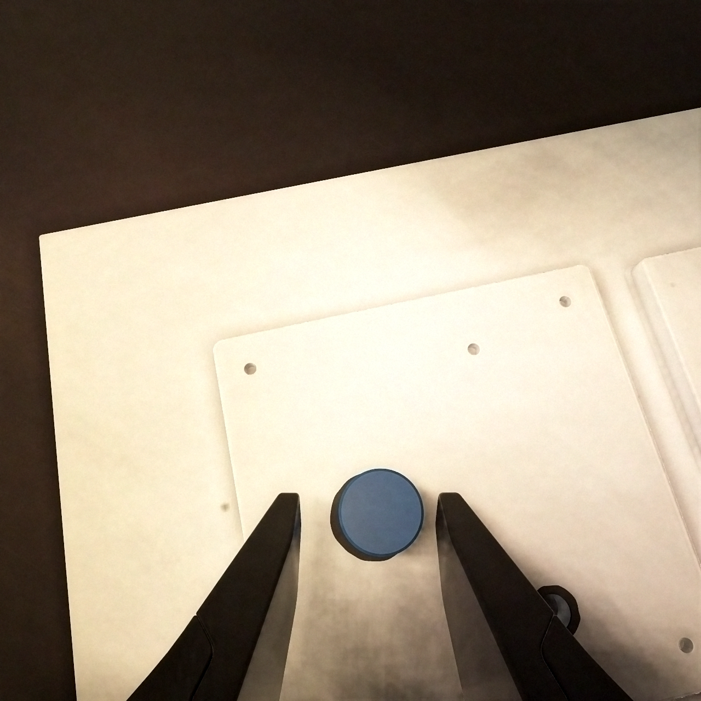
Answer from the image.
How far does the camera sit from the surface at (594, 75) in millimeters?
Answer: 206 millimetres
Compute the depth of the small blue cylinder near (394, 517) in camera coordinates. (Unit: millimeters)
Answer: 110 millimetres
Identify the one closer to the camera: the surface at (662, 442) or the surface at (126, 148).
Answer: The surface at (662, 442)
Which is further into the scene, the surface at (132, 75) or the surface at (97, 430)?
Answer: The surface at (132, 75)
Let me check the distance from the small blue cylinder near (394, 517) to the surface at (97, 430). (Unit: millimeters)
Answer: 96 millimetres
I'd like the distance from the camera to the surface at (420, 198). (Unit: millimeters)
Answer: 184 millimetres
